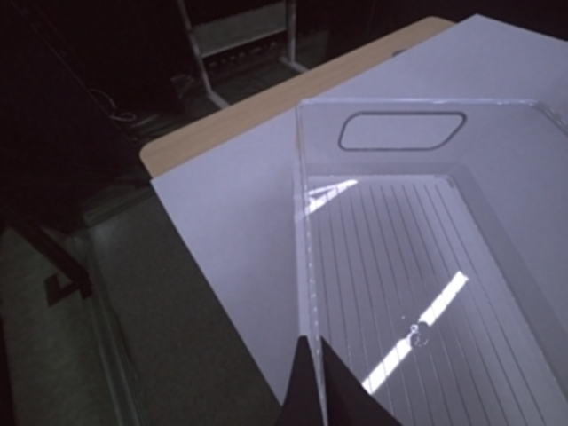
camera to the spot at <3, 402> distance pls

Approximately 61.5 cm

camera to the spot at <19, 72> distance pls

Approximately 63.8 cm

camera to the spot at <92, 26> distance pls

Approximately 97.5 cm

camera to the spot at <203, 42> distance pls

Approximately 123.2 cm

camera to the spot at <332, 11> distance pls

Approximately 134.8 cm

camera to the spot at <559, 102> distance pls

Approximately 30.4 cm

